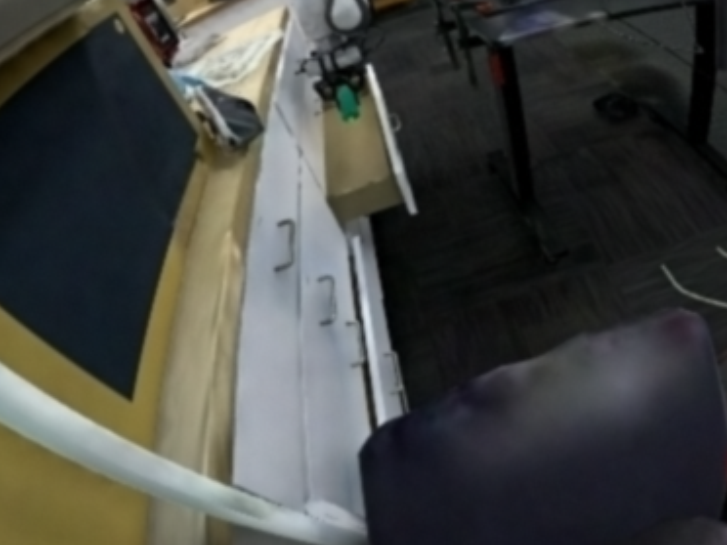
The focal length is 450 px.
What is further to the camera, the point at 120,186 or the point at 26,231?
the point at 120,186

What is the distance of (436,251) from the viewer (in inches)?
63.00

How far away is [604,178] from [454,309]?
0.798 meters

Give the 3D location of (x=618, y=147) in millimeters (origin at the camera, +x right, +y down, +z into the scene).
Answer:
(1036, -528, 1615)

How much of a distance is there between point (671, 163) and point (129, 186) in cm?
180.7

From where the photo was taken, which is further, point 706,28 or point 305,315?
point 706,28

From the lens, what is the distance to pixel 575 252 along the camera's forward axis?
4.528ft

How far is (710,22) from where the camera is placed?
1023mm

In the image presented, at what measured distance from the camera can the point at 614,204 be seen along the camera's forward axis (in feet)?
4.740

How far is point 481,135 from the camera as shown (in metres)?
1.950

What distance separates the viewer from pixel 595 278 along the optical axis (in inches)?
50.93

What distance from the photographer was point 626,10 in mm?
803

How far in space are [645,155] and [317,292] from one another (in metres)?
1.506

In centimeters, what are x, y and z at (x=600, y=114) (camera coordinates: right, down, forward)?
(105.2, -72.7, 176.6)

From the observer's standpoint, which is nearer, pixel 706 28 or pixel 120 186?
pixel 120 186

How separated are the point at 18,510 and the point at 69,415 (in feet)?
0.364

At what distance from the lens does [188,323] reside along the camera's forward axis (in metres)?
0.463
